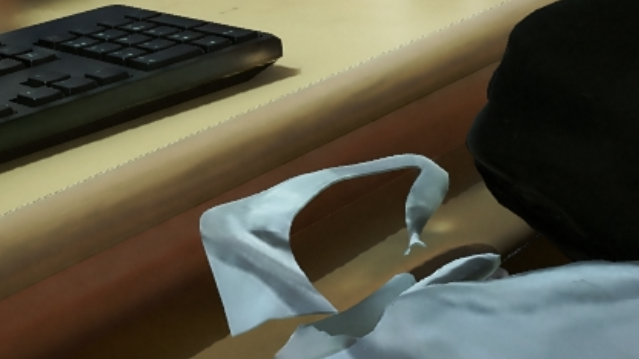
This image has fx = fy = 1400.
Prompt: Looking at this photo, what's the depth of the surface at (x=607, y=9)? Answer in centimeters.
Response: 45.7 centimetres

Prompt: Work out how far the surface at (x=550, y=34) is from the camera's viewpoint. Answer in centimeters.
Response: 47.7 centimetres

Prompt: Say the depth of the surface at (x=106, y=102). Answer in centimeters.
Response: 65.1 centimetres

